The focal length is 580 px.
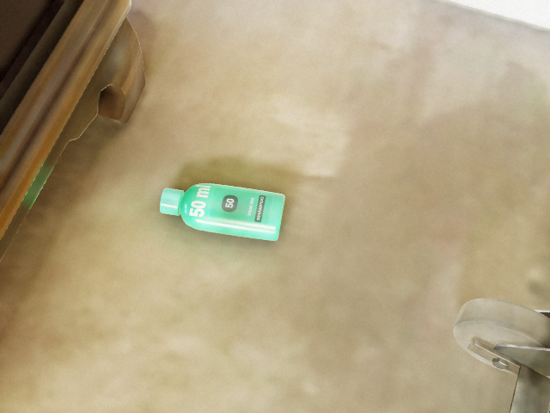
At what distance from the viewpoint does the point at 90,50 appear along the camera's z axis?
40.8cm

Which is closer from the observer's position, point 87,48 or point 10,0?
point 10,0

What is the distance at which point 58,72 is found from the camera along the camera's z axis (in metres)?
0.391

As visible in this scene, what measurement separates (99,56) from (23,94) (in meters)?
0.069

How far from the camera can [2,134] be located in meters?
0.355

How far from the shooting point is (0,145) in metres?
0.353

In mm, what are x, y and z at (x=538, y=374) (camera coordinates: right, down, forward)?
(179, 114, 392)

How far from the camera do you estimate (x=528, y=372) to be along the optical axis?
1.287 ft

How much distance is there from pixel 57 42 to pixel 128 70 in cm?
8.1

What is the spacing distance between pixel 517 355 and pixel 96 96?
35.6cm

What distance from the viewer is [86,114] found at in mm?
433

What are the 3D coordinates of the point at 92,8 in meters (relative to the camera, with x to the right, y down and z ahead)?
(-0.132, -0.144, 0.418)

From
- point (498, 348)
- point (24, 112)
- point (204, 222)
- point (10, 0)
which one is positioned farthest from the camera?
point (204, 222)

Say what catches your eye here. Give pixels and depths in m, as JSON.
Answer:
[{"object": "small green bottle", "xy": [216, 204], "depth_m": 0.456}]

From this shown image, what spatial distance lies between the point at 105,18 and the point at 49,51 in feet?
0.187

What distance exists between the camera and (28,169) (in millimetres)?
363

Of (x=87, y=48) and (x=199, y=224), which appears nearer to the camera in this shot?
(x=87, y=48)

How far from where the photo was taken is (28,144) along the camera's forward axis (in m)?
0.367
